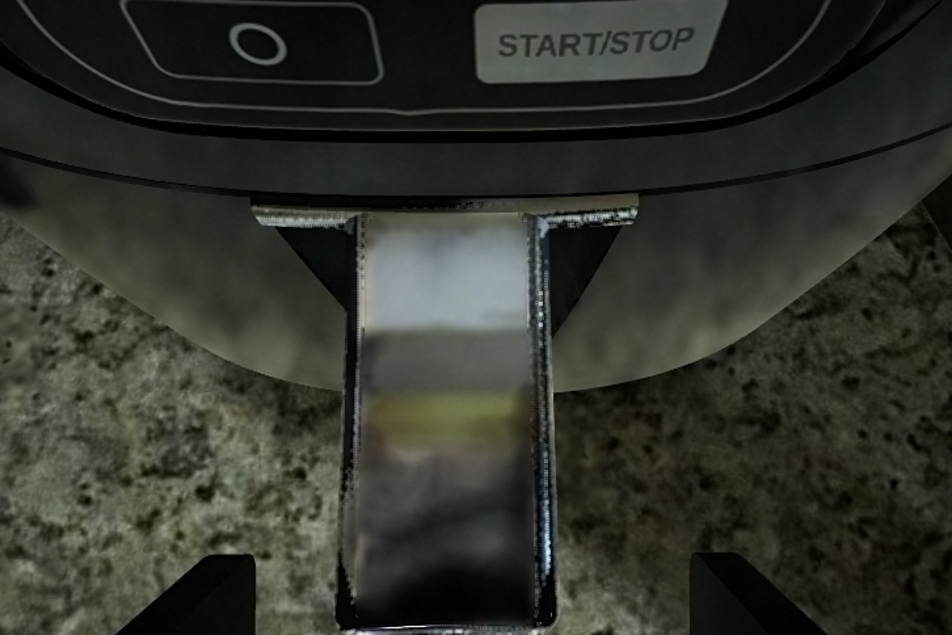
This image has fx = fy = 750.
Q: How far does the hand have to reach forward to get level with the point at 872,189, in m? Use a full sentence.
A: In the gripper's forward direction, the gap from the tips to the point at 872,189 measures 0.008m.
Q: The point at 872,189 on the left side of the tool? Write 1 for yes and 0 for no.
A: 0
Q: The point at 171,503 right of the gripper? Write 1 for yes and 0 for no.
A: 0
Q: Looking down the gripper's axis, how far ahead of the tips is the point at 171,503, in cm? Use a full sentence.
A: Along where the gripper points, the separation between its tips and the point at 171,503 is 14.7cm.
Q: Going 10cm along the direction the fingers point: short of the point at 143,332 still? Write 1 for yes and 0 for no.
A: 1
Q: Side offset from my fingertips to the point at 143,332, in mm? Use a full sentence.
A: Measured sideways from the fingers, the position of the point at 143,332 is 120mm to the left.
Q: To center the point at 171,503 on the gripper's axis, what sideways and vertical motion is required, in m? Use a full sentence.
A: To center the point at 171,503 on the tool axis, the gripper moves 0.103m to the left and 0.016m down.
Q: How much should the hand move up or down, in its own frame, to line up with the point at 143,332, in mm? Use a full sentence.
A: The gripper's vertical error to the point at 143,332, expressed in its own frame, is 41mm up.
